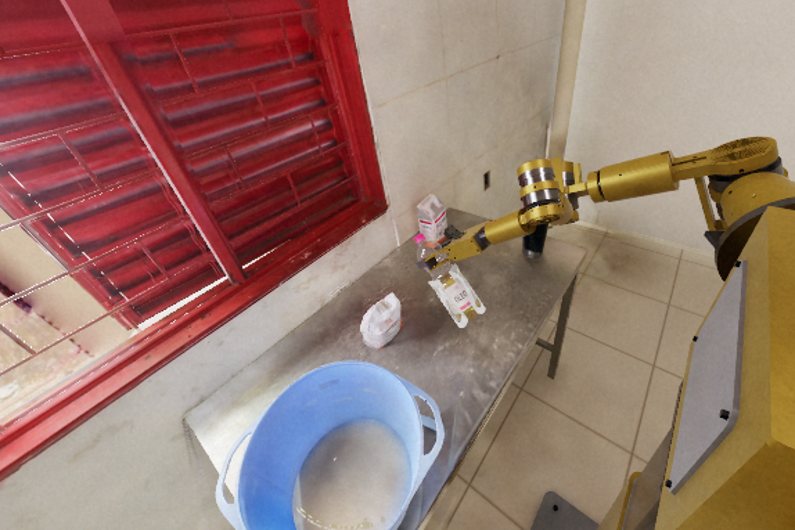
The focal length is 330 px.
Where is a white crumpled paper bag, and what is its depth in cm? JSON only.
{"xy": [378, 317], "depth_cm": 87.0}
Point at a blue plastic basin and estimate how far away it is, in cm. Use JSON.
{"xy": [331, 478], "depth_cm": 65.7}
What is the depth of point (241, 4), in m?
0.797
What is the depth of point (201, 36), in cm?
75.9
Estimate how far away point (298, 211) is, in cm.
108.0
